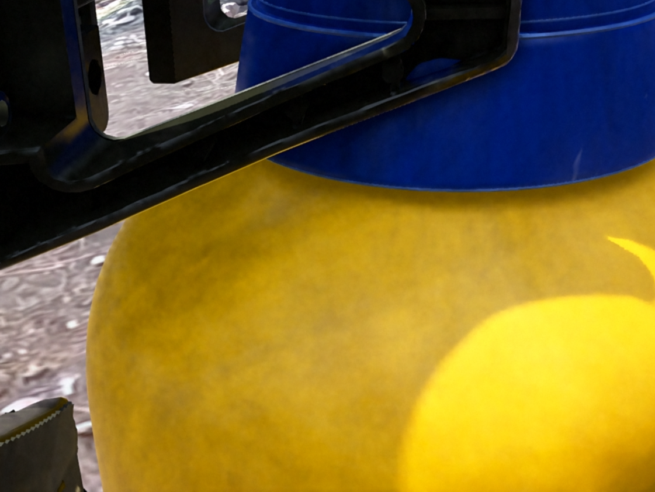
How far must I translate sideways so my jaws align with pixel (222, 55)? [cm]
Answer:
3.5 centimeters left.
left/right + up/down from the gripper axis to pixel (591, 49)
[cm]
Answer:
2.9 centimeters right; 5.0 centimeters up.
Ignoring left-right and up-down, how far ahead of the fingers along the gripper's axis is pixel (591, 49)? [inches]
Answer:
Approx. 0.8 inches.
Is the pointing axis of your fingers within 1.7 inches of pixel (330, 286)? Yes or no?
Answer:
Yes.
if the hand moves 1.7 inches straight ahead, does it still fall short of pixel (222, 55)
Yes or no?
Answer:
Yes.
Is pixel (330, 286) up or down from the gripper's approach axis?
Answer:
Up.
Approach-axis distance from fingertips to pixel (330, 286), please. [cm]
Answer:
Approx. 0.8 centimeters.
